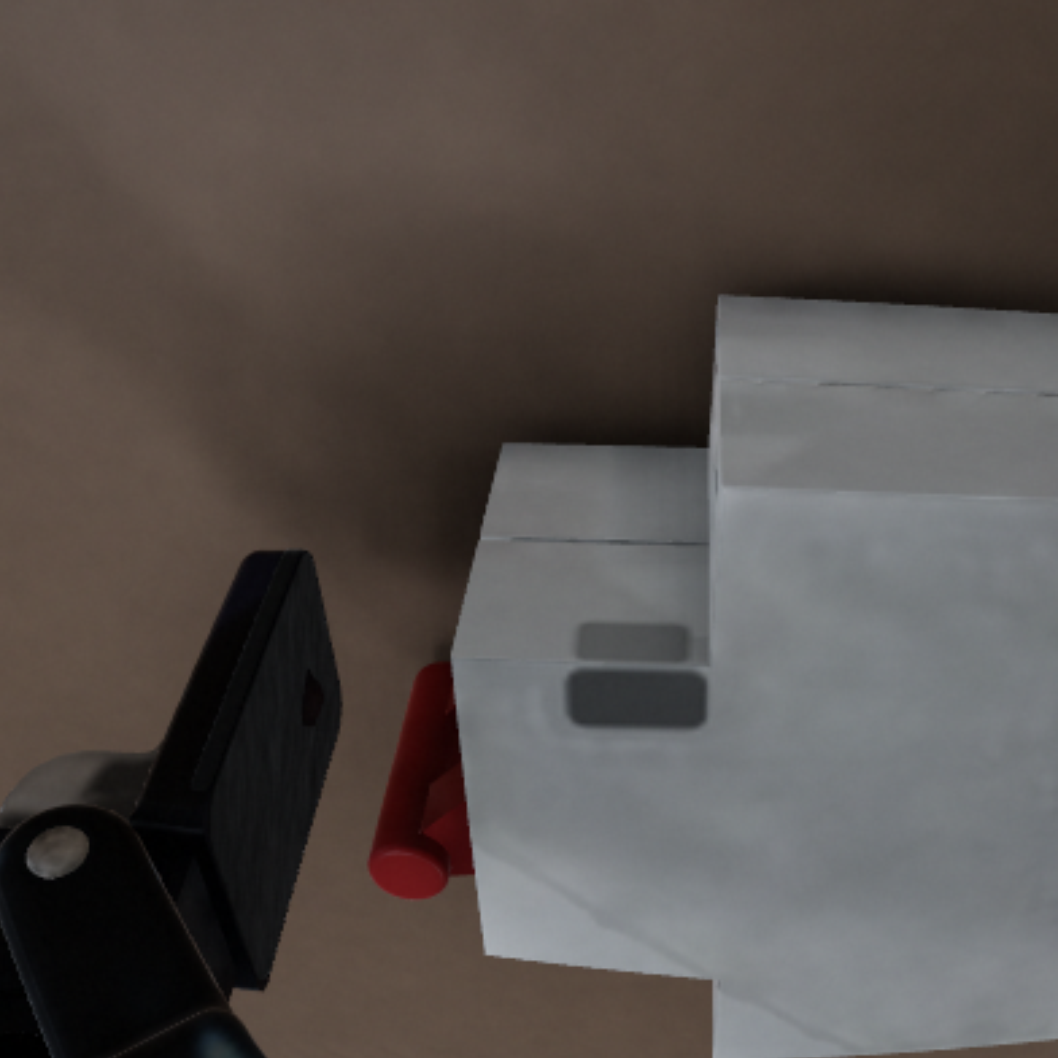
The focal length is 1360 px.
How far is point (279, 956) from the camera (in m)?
0.19
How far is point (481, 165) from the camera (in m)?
0.13
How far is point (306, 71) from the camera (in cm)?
12.2
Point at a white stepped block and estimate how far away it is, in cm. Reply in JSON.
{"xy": [678, 781], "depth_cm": 11.8}
